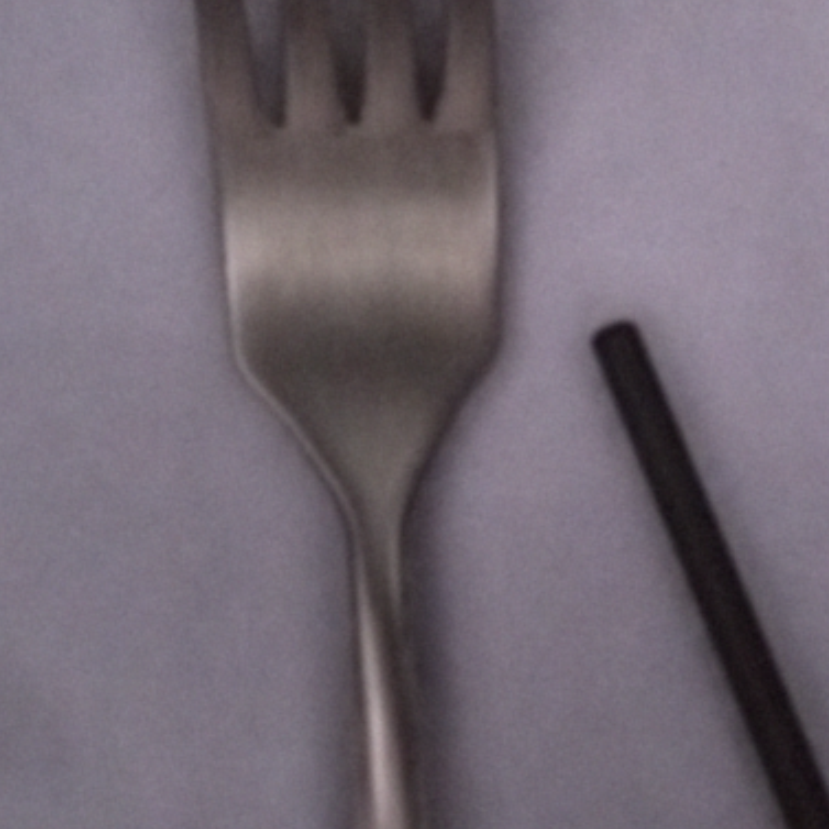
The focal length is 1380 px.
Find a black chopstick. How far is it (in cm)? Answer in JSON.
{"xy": [766, 713], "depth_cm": 12.0}
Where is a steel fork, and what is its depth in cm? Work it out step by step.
Pixel: (324, 330)
Edge pixels: (244, 379), (496, 359)
Size in pixels = √((496 − 244)² + (379 − 359)²) = 253 px
Actual size ≈ 2.1 cm
Depth = focal length × actual size / size in pixels = 1380 × 2.1 / 253 = 11.5 cm
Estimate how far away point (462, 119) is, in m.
0.110
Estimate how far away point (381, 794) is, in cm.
11.6
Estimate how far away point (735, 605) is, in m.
0.118
